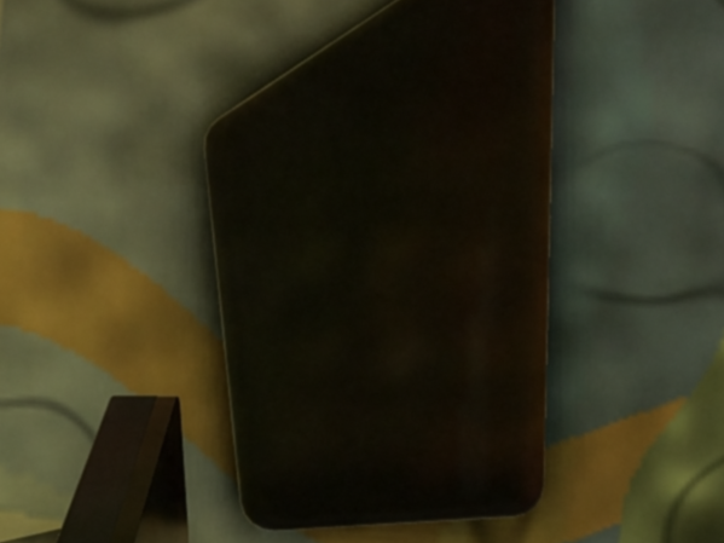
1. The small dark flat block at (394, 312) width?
approx. 5.1 cm
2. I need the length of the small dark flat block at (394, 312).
approx. 7.7 cm
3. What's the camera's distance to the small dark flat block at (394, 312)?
approx. 23.4 cm
